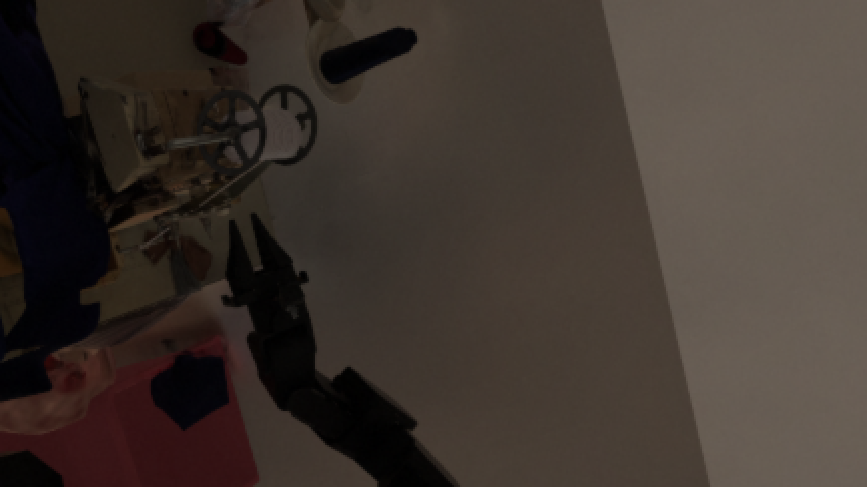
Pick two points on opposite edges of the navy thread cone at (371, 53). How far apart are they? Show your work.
Actual span ~ 14.3 cm
Edge pixels: (321, 71), (417, 38)
Span in the image = sqrt((417 - 321)**2 + (71 - 38)**2) = 102 px
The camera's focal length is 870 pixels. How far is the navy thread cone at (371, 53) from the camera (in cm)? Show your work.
Depth = focal length * actual span / span in the image = 870 * 14.3 / 102 = 122.0 cm
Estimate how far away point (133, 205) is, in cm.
103.7
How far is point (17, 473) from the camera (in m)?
1.485
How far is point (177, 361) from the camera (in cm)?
162.4
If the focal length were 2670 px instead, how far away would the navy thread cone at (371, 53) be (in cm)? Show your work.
Depth = focal length * actual span / span in the image = 2670 * 14.3 / 102 = 374.3 cm
